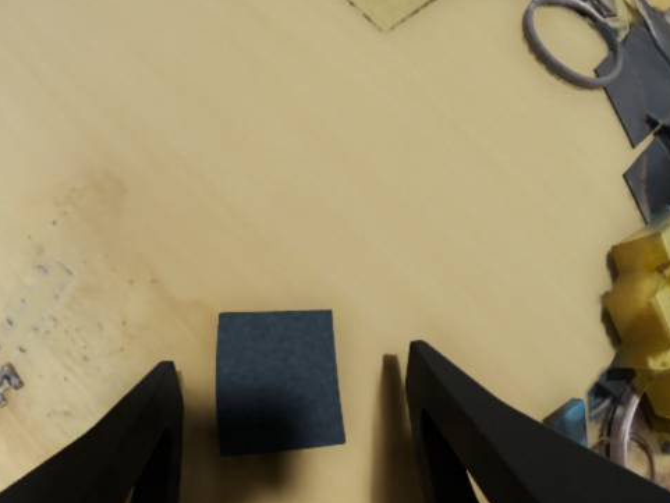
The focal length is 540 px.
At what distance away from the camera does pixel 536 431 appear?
7.0 centimetres

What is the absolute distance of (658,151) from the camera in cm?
14.6

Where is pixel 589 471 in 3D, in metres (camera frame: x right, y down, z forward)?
(0.032, 0.028, 0.059)

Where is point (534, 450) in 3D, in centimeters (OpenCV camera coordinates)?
(2.7, 2.7, 6.5)

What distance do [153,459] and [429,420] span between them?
0.186ft

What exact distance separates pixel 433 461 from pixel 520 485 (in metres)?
0.042

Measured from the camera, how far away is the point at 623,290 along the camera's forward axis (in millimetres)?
132

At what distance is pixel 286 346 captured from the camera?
126 mm

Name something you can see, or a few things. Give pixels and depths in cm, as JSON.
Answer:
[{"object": "dark blue-grey square", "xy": [254, 356], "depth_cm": 12.5}]

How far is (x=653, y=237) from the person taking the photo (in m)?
0.121

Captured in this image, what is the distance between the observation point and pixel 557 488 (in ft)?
0.185

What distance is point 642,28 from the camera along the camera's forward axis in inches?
6.05

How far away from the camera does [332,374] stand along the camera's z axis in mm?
125
